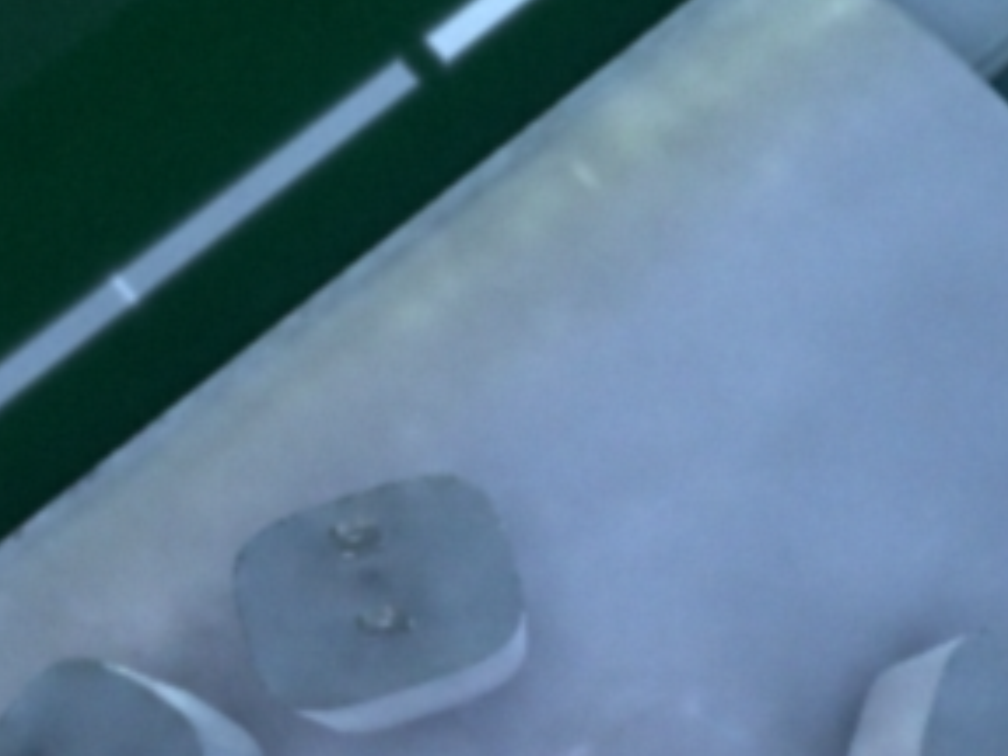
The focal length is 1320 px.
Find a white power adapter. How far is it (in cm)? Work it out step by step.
Location: (425, 617)
Endpoints: (248, 651), (514, 562)
Size in the image = √((514 - 248)² + (651 - 562)²) = 280 px
Actual size ≈ 4.0 cm
Distance = focal length · actual size / size in the image = 1320 · 4.0 / 280 = 18.9 cm
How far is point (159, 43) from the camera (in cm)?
28.9
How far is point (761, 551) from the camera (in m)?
0.24
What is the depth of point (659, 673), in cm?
23.5
